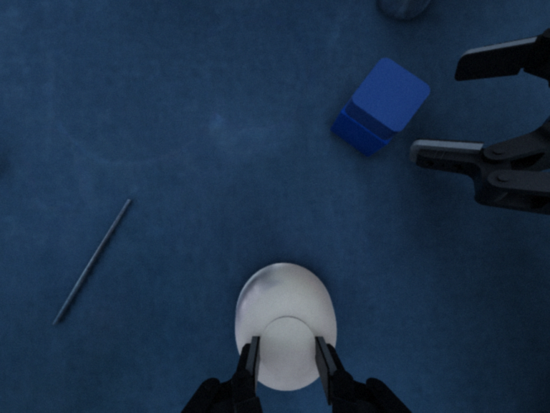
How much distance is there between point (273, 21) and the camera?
0.787 ft

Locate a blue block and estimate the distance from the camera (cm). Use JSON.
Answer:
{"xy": [386, 87], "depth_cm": 17.1}

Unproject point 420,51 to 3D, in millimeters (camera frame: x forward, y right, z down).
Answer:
(234, 199, -212)

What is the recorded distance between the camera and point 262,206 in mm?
223

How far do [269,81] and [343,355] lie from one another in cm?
36.6

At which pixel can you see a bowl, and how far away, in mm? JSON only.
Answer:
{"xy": [276, 312], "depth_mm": 155}

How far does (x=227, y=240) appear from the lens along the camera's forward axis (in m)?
0.221

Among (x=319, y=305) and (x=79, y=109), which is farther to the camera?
(x=79, y=109)

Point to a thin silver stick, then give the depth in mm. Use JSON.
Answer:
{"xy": [117, 220], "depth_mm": 220}

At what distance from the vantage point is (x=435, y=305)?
8.34 inches

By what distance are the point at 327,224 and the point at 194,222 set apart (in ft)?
0.566

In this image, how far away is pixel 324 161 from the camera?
226mm

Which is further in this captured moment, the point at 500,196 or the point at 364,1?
the point at 364,1

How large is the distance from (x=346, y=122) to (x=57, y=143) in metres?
0.380

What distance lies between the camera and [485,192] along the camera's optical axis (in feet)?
0.347

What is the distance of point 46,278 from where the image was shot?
220 mm

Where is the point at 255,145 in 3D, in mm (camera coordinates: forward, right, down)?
(229, -26, -82)

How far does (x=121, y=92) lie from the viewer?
0.774ft

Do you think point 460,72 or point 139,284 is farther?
point 139,284

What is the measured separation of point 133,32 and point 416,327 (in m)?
0.543
